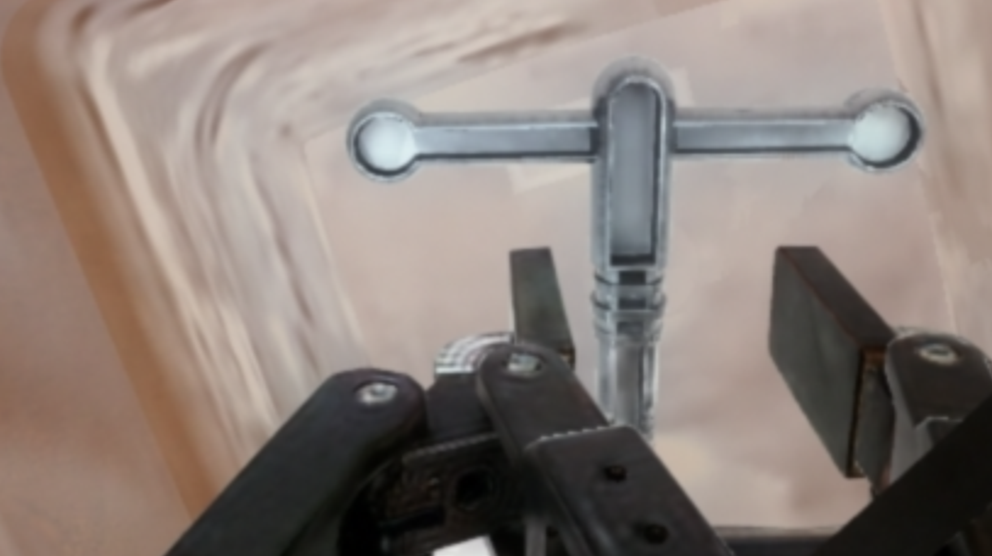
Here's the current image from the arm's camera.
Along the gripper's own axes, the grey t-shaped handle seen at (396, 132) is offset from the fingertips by 0.047 m left, 0.020 m up and 0.036 m forward.
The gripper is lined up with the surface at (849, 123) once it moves 0.044 m right and 0.023 m up.
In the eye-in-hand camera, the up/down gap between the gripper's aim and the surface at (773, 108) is 0.026 m up.
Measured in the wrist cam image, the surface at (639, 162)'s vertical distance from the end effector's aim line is 0.015 m up.
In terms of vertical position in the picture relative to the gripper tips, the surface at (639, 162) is further up.
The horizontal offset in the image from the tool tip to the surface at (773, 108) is 0.028 m right.
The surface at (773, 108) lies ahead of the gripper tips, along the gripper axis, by 0.033 m.
